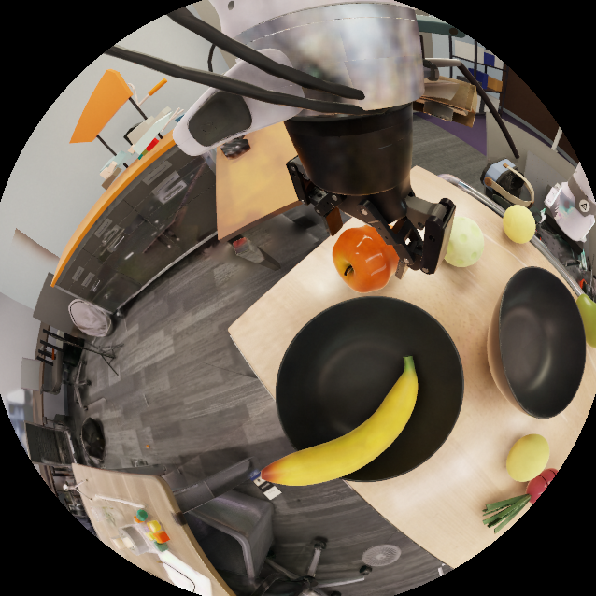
the yellow banana near (306,467) camera depth (cm):
11.9
distance from the yellow banana near (306,467) to the black bowl near (532,360) (cm):
30.1
pixel (305,62) distance from viewpoint (cm):
4.1
the black bowl near (532,360) distance from viewpoint (cm):
15.1
